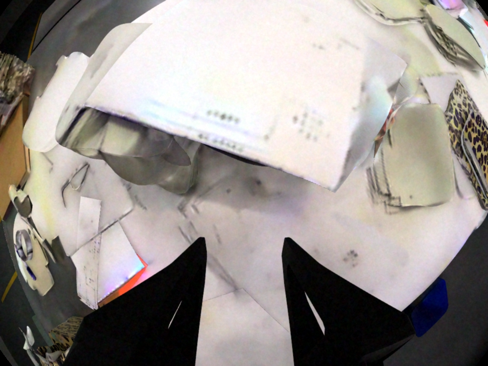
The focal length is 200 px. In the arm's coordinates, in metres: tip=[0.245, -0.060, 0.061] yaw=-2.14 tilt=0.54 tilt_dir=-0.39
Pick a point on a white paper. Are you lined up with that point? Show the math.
White paper: pixel (89, 229)
Where the gripper would land: (255, 217)
Gap right in the image ≈ -0.278 m
Gap up in the image ≈ -0.037 m
Image right, in the arm's axes = (cos(yaw), sin(yaw)) = (cos(-2.14), sin(-2.14)) = (-0.539, -0.842)
Image up, in the arm's axes = (-sin(yaw), cos(yaw)) = (0.842, -0.539)
Move = gap right × image right + gap up × image up = -0.278 × (-0.539, -0.842) + (-0.037) × (0.842, -0.539) = (0.119, 0.254) m
Goal = tip + move = (0.245, -0.060) + (0.119, 0.254) = (0.364, 0.194) m
Distance to move = √(0.119² + 0.254²) = 0.280 m
Lined up (within 0.02 m)? 0.280 ≥ 0.02, so no
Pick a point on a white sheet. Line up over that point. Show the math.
White sheet: pixel (115, 256)
Where the gripper would land: (255, 217)
Gap right in the image ≈ -0.217 m
Gap up in the image ≈ -0.073 m
Image right, in the arm's axes = (cos(yaw), sin(yaw)) = (cos(-2.14), sin(-2.14)) = (-0.539, -0.842)
Image up, in the arm's axes = (-sin(yaw), cos(yaw)) = (0.842, -0.539)
Move = gap right × image right + gap up × image up = -0.217 × (-0.539, -0.842) + (-0.073) × (0.842, -0.539) = (0.055, 0.222) m
Goal = tip + move = (0.245, -0.060) + (0.055, 0.222) = (0.300, 0.162) m
Distance to move = √(0.055² + 0.222²) = 0.229 m
Lined up to begin with (within 0.02 m)? 0.229 ≥ 0.02, so no
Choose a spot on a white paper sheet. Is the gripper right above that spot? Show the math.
White paper sheet: pixel (304, 71)
Where the gripper would land: (255, 217)
Gap right in the image ≈ 0.043 m
Gap up in the image ≈ 0.124 m
Image right, in the arm's axes = (cos(yaw), sin(yaw)) = (cos(-2.14), sin(-2.14)) = (-0.539, -0.842)
Image up, in the arm's axes = (-sin(yaw), cos(yaw)) = (0.842, -0.539)
Move = gap right × image right + gap up × image up = 0.043 × (-0.539, -0.842) + 0.124 × (0.842, -0.539) = (0.081, -0.103) m
Goal = tip + move = (0.245, -0.060) + (0.081, -0.103) = (0.326, -0.163) m
Distance to move = √(0.081² + (-0.103)²) = 0.131 m
Lined up (within 0.02 m)? 0.131 ≥ 0.02, so no
